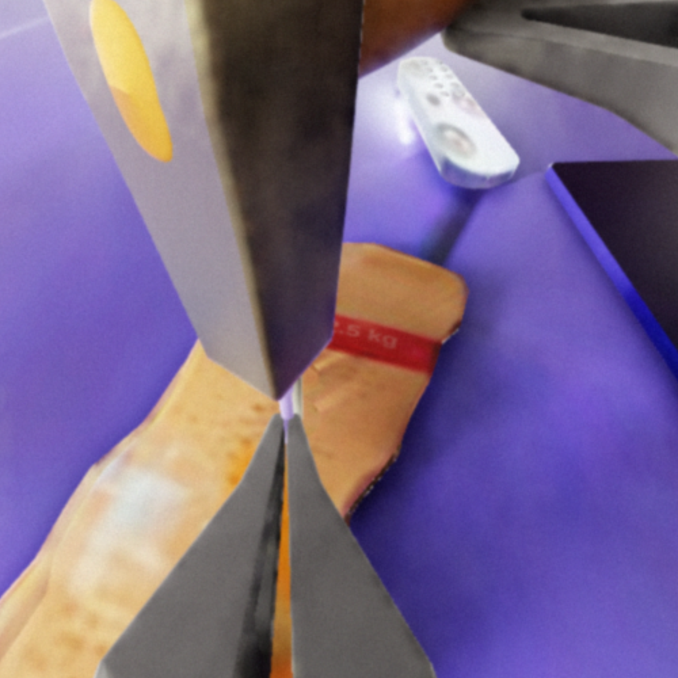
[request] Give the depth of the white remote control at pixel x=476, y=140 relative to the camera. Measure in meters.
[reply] Roughly 0.302 meters.
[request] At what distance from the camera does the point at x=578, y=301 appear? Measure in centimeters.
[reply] Close to 23.2 centimeters.
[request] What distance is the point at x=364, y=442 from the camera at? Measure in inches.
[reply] The depth is 5.9 inches.
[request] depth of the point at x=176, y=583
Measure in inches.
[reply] The point at x=176, y=583 sits about 2.3 inches away.
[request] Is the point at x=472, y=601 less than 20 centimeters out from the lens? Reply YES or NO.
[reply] YES
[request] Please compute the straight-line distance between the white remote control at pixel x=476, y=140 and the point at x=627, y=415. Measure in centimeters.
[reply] Best guess: 21.5 centimeters.
